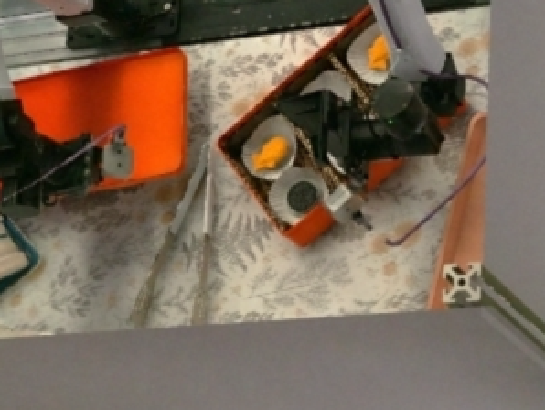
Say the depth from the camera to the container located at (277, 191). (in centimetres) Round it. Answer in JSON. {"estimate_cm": 250}
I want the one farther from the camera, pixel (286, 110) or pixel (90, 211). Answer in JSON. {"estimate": "pixel (90, 211)"}
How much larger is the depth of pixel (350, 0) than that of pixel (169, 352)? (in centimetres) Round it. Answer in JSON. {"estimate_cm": 109}
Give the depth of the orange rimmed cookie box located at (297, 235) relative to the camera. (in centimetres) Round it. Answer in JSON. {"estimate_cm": 243}
